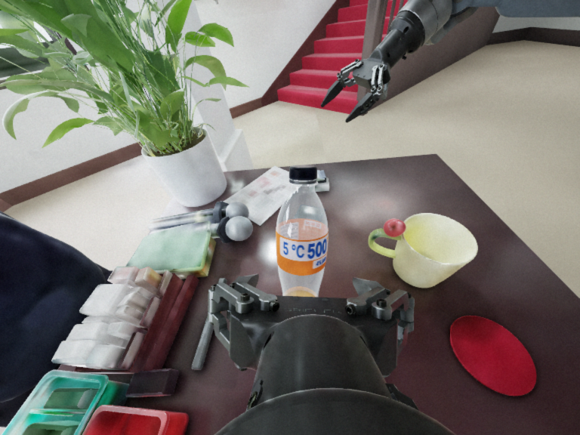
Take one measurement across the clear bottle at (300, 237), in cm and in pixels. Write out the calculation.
True size ≈ 6.1 cm
Edges: (275, 237), (328, 237)
Size in the image = 328 - 275 = 53 px
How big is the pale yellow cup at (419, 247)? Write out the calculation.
True size ≈ 12.0 cm
Edges: (395, 272), (449, 218)
Size in the image = sqrt((449 - 395)^2 + (272 - 218)^2) = 76 px
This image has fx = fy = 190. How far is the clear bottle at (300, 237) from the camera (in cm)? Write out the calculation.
Depth = focal length * true size / size in the image = 190 * 6.1 / 53 = 21.9 cm
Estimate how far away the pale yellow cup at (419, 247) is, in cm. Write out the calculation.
Depth = focal length * true size / size in the image = 190 * 12.0 / 76 = 30.0 cm
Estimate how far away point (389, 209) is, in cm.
45.5
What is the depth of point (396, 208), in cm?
45.4
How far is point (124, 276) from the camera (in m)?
0.324
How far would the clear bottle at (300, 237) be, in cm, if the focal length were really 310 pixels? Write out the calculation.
Depth = focal length * true size / size in the image = 310 * 6.1 / 53 = 35.7 cm
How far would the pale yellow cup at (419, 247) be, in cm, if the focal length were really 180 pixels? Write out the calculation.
Depth = focal length * true size / size in the image = 180 * 12.0 / 76 = 28.4 cm
